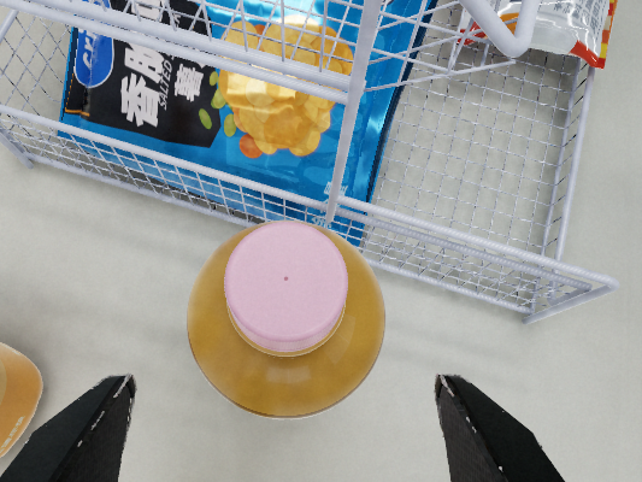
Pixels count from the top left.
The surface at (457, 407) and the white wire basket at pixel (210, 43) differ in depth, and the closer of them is the surface at (457, 407).
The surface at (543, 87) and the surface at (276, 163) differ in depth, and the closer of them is the surface at (276, 163).
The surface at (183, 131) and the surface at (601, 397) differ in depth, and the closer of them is the surface at (183, 131).
